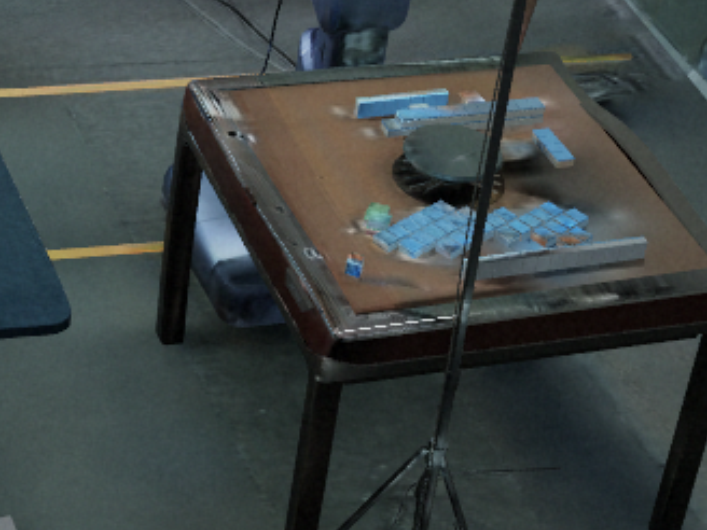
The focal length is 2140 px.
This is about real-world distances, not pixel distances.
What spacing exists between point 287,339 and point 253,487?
587 mm

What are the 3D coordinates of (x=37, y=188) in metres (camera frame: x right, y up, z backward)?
(-0.871, 0.211, -5.862)

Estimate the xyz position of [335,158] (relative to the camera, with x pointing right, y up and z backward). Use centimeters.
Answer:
(-4.1, 24.0, -480.0)

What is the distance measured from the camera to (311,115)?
4.94 meters

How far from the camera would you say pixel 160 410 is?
5.16m

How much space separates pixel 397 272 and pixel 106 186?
1657 mm

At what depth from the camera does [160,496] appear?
16.107 ft

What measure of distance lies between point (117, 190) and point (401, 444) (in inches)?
48.74

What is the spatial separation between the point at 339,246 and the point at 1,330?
0.78m

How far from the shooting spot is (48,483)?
4.89 metres

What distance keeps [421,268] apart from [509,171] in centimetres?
46.8

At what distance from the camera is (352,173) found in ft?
15.61

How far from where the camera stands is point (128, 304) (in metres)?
5.49

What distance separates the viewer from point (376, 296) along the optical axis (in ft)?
14.41

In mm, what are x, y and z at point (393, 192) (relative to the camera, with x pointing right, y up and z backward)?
(88, 159, -4717)

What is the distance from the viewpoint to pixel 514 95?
5.13 m

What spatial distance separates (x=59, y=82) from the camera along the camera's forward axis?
20.763 ft

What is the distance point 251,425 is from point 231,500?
11.03 inches
